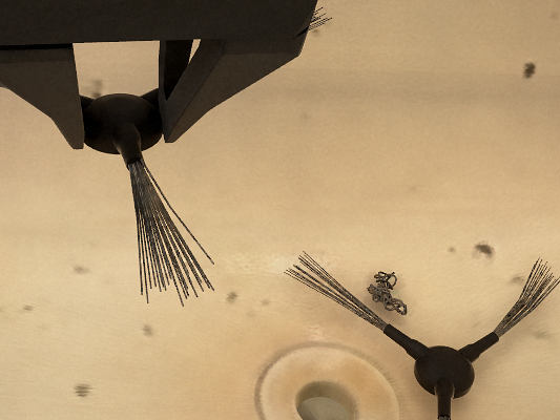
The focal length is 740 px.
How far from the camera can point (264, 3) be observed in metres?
0.153

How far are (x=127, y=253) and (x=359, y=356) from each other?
122 millimetres

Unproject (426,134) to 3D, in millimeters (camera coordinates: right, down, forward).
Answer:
(75, -38, 378)

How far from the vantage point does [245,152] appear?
0.365 metres

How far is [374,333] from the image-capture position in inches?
14.01

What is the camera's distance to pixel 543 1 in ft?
1.148

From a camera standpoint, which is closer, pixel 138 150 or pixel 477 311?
pixel 138 150

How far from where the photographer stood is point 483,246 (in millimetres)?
396

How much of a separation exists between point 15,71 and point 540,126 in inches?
11.93

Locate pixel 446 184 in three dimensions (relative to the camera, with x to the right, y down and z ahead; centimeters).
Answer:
(8.8, -1.4, 39.3)

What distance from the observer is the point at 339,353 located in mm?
347

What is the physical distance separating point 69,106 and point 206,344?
181 mm

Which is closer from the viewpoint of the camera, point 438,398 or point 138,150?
point 138,150

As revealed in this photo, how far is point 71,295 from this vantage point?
0.344m

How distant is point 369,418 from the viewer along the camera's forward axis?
1.047 ft

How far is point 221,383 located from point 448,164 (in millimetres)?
165

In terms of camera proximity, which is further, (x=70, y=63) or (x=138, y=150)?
(x=138, y=150)
